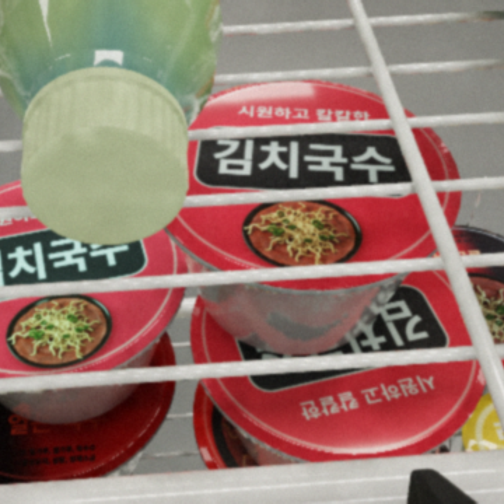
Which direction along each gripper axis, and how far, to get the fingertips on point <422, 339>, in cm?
9.6 right, then 9.8 down, then 18.3 forward
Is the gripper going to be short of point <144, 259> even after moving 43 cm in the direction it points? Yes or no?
no
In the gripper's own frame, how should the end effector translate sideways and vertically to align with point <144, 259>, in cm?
1.7 left, then 8.4 down
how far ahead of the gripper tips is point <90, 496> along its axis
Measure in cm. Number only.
1.8
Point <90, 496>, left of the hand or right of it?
left
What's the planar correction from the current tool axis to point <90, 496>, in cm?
1.8 left, then 1.5 down
